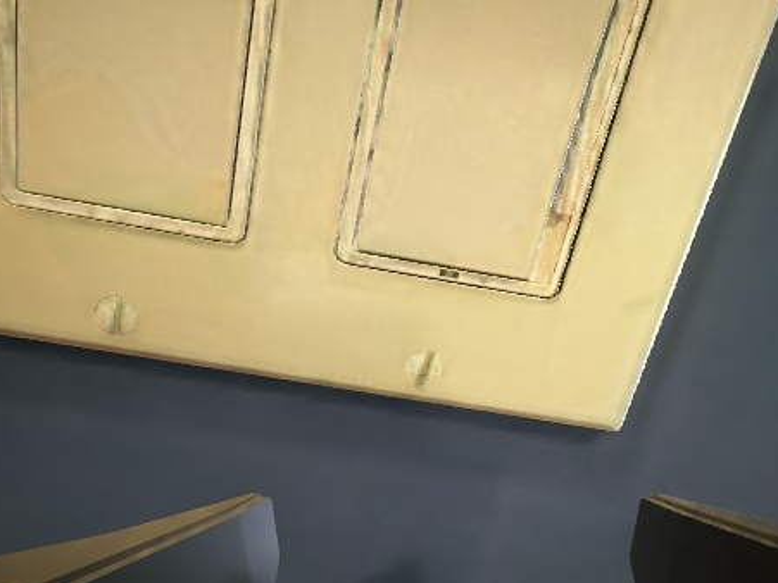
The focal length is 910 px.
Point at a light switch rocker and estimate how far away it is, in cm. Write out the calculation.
Position in the image: (528, 61)
Opposite edges: (383, 105), (570, 141)
Apparent span = √((570 - 383)² + (141 - 105)²) = 190 px
Real span ≈ 2.5 cm
Distance = focal length × real span / apparent span = 910 × 2.5 / 190 = 12.0 cm
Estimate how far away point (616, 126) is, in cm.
12.2
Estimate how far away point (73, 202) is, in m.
0.124
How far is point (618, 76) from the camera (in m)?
0.118
